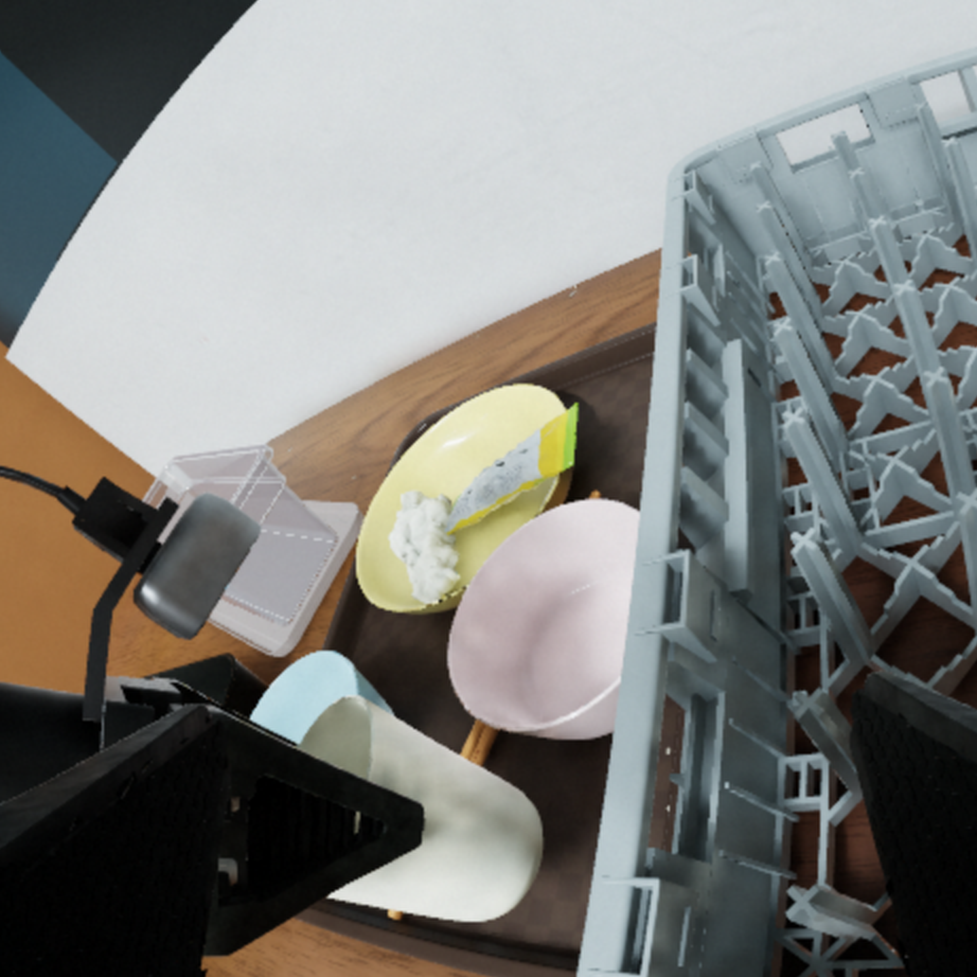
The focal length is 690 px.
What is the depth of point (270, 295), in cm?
67.3
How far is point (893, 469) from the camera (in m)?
0.277
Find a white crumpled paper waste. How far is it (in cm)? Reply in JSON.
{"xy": [435, 560], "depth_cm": 44.4}
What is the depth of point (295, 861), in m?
0.181
